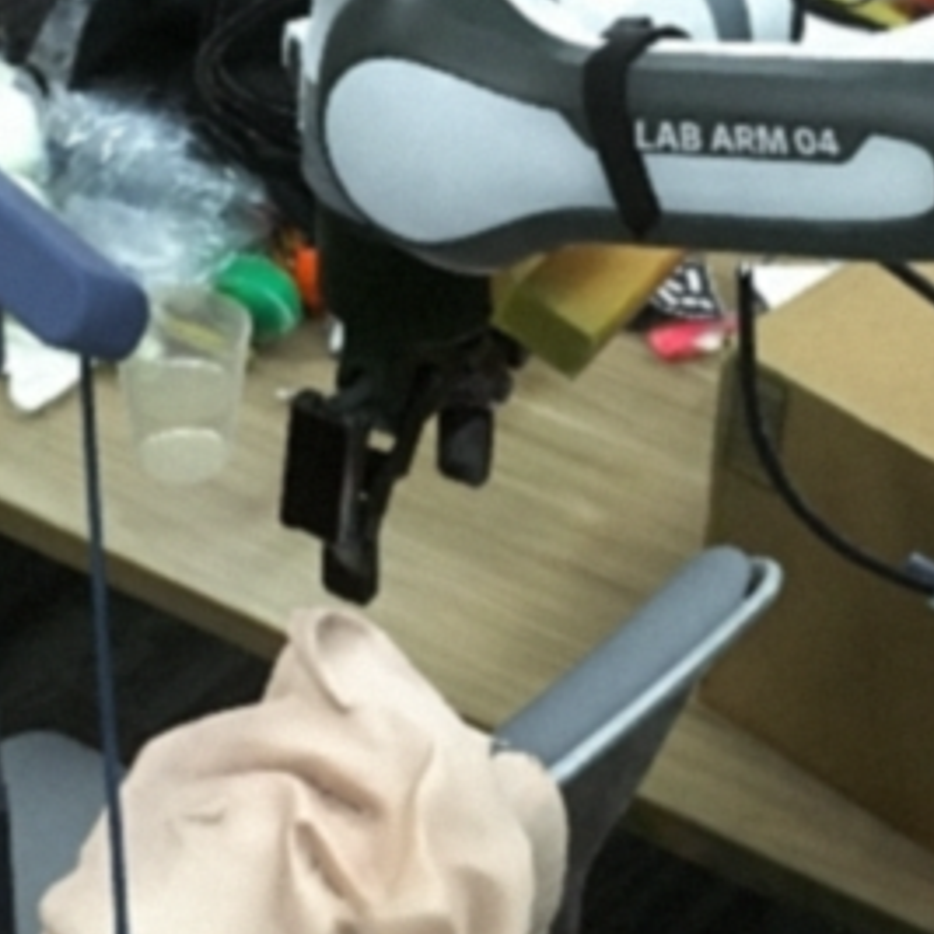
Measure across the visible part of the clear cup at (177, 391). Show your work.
Real size ≈ 12.7 cm
Edge pixels: (164, 482), (194, 286)
Apparent size = √((194 − 164)² + (482 − 286)²) = 198 px
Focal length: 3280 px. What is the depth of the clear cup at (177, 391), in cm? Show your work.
Distance from the camera = focal length × real size / apparent size = 3280 × 12.7 / 198 = 210.4 cm
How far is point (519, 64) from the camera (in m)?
0.996
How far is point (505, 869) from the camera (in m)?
1.298
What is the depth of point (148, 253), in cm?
224.9
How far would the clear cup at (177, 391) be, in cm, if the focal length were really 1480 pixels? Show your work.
Distance from the camera = focal length × real size / apparent size = 1480 × 12.7 / 198 = 94.9 cm
